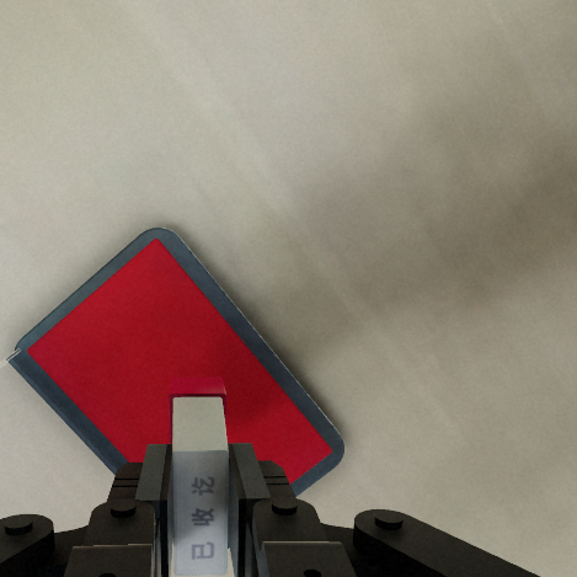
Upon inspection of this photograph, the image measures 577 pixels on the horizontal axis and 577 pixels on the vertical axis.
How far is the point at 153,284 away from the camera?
22.6 cm

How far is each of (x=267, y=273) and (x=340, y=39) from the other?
0.09 m

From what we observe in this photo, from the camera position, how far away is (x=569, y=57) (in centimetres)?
25.8

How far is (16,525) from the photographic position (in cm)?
9.1

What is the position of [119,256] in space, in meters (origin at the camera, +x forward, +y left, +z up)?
(0.224, 0.066, 0.011)

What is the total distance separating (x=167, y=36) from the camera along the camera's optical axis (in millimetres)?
231

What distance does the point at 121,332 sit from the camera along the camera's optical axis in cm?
22.5

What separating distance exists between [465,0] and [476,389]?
0.492 ft

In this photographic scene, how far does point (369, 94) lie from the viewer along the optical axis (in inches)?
9.66

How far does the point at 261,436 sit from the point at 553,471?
0.14 meters

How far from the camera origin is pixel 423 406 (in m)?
0.26

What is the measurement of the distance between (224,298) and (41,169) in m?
0.09

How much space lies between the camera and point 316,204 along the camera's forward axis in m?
0.24

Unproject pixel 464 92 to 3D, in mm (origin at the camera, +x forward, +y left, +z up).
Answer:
(252, -64, 71)

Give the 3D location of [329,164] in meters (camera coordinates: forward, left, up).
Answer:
(0.245, -0.013, 0.046)

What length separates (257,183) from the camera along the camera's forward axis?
9.46 inches

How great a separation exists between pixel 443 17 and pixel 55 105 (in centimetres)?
14.8
